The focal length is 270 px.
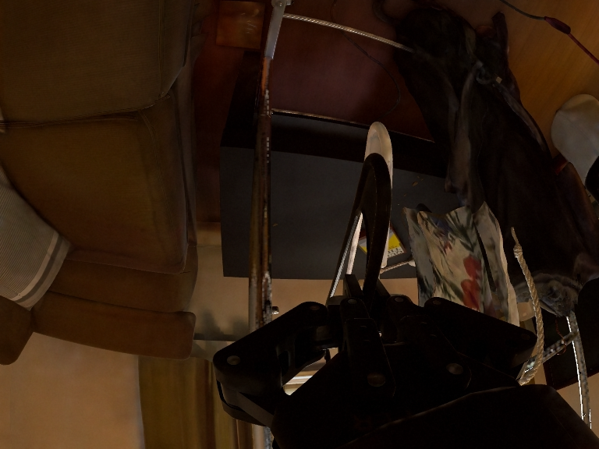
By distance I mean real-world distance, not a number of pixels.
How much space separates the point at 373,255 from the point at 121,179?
488mm

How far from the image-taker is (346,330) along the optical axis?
0.093m

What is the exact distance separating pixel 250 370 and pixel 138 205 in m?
0.537

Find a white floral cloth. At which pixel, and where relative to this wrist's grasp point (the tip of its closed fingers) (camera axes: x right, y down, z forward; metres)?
(442,271), offset (0.166, 0.026, 0.176)

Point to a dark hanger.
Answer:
[378,217]

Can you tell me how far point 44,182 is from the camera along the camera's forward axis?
41.3 cm

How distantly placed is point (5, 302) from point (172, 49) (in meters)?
0.927

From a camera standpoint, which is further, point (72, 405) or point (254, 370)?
point (72, 405)

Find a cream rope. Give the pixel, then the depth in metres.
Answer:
(535, 300), 0.310 metres

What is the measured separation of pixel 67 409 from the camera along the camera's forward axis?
687 mm

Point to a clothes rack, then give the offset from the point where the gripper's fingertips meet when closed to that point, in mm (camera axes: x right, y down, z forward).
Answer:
[260, 252], offset (-81, -10, 123)

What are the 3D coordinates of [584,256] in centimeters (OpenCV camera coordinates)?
(63.7, 7.1, 35.4)

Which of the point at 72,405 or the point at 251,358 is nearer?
the point at 251,358

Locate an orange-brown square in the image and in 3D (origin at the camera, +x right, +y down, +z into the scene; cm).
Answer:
(232, 15), at (-17.5, -54.0, 53.5)

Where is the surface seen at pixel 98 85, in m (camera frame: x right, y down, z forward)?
(-0.285, -0.198, 0.271)

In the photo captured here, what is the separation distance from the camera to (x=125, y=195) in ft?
1.516

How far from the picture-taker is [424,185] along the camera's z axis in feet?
1.725

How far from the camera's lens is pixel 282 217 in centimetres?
59.4

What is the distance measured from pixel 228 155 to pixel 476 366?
433 millimetres

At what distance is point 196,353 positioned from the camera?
98.8cm

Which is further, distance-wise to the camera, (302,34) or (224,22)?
(302,34)

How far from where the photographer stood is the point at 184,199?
0.638 m
